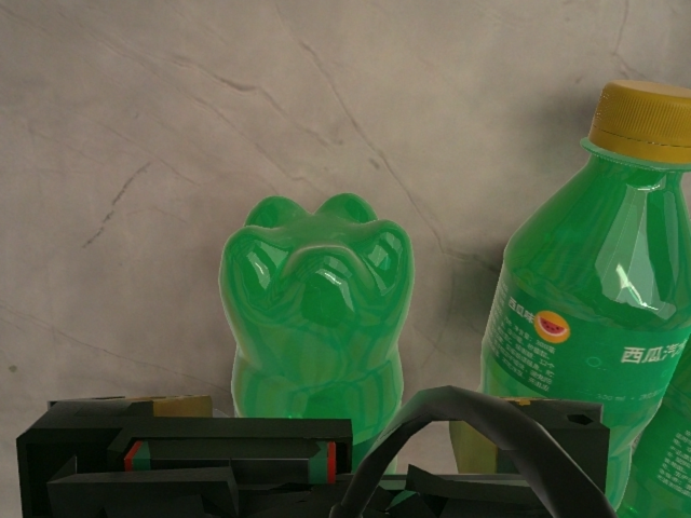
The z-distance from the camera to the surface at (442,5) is 0.182 m.
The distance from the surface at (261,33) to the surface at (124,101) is 0.053 m.
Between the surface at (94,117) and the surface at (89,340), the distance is 0.096 m.
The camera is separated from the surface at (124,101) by 0.195 m.
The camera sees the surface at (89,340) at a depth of 0.241 m.
